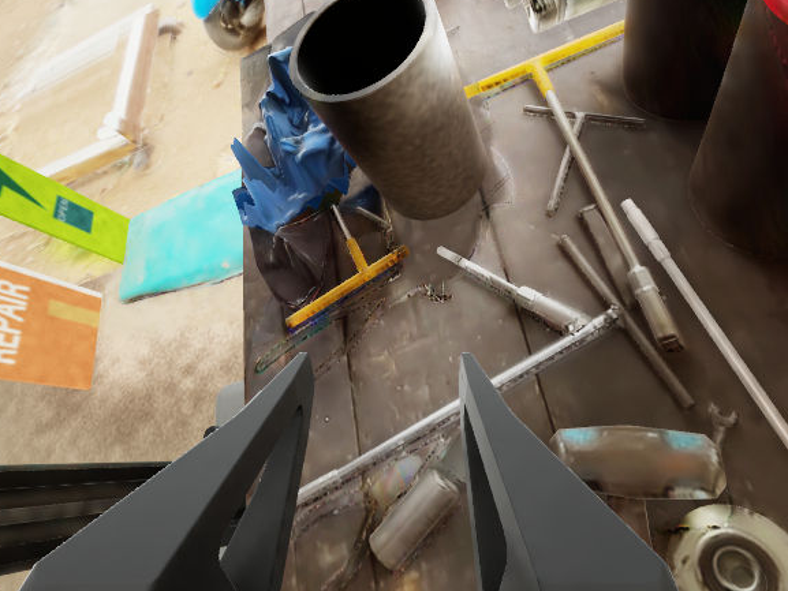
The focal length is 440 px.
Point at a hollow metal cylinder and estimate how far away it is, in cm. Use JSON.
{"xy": [354, 59], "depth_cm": 31.1}
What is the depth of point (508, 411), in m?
0.10
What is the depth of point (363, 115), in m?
0.25
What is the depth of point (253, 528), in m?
0.11
